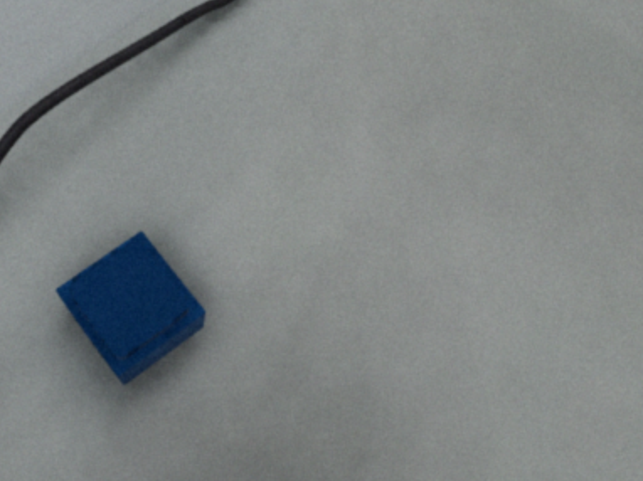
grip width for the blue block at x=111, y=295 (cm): 3.2
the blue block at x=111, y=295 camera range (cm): 17.1
